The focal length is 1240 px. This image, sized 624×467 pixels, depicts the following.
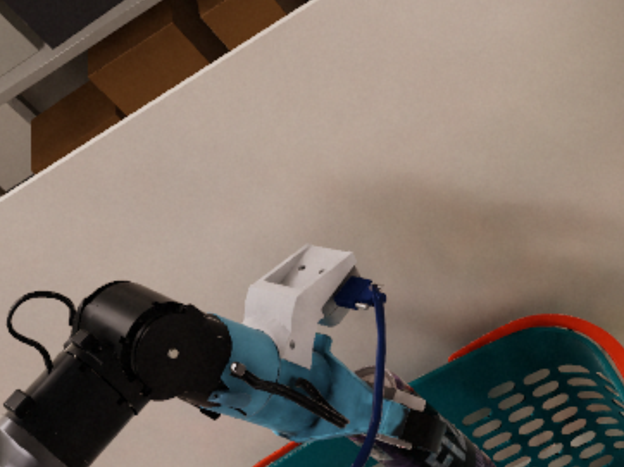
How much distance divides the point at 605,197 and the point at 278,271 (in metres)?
0.29

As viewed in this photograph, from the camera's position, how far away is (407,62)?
848 millimetres

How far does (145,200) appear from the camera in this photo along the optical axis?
2.945 feet

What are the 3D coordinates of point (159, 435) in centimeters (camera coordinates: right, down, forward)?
(-13.1, 17.3, 107.3)

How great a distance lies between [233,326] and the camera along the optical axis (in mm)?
772

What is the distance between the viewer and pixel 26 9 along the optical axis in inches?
98.44

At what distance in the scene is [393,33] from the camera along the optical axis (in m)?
0.83

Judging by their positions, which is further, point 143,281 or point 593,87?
point 143,281

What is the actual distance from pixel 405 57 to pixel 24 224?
29.8cm

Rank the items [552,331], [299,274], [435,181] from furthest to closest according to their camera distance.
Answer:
[552,331] > [435,181] > [299,274]

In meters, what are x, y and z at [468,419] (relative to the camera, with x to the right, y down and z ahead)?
(0.142, 0.169, 1.121)

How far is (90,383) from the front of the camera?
27.68 inches

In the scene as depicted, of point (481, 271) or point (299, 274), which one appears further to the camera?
point (481, 271)

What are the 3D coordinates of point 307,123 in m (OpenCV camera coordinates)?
(-0.003, -0.078, 0.871)

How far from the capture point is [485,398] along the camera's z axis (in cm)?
104.0

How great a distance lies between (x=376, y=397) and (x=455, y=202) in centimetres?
23.6

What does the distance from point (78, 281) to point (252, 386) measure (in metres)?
0.24

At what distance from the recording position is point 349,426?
79.8 centimetres

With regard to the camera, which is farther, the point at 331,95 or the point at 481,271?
the point at 481,271

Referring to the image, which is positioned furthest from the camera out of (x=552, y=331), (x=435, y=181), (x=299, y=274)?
(x=552, y=331)

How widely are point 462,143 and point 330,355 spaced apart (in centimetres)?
19.2

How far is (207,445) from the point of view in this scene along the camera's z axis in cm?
109.2

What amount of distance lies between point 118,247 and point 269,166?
0.13 m
